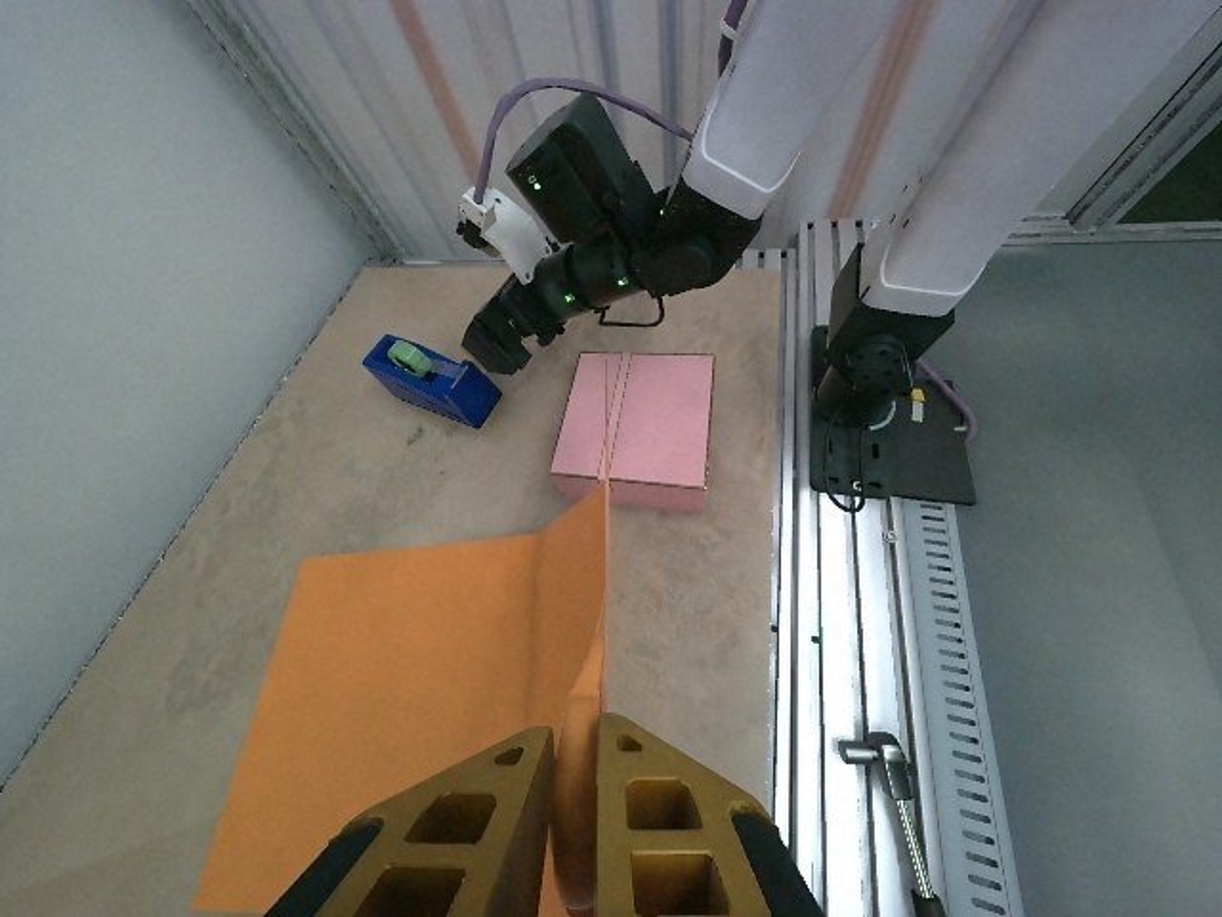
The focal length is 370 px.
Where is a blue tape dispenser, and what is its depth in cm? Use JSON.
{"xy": [403, 367], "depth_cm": 44.7}
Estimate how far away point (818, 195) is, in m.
0.500
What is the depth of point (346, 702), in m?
0.349
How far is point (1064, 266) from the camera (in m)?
0.425
